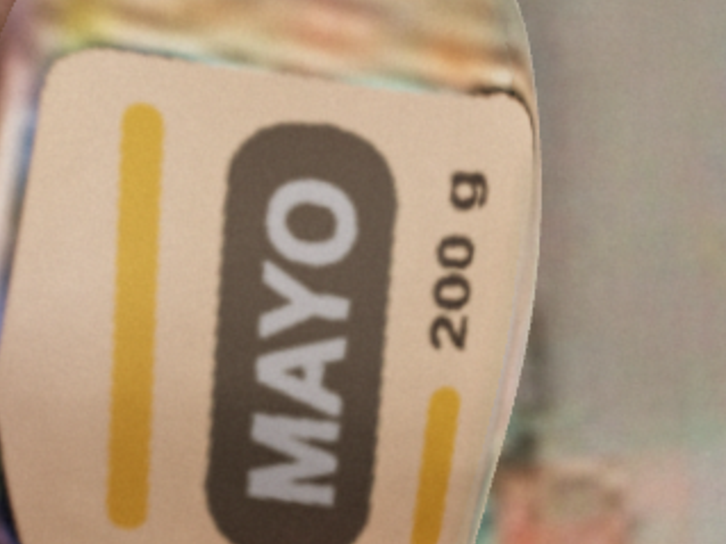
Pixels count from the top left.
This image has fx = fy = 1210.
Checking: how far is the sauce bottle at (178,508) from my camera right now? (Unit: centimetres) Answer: ~15.2 cm.
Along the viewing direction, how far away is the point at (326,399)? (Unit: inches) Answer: ~6.0 in.
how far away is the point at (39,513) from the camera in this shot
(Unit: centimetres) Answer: ~15.2 cm.
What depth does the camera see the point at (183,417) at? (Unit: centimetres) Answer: ~15.0 cm.
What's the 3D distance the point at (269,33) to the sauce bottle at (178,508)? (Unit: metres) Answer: ~0.060 m.
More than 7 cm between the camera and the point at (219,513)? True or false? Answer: True.
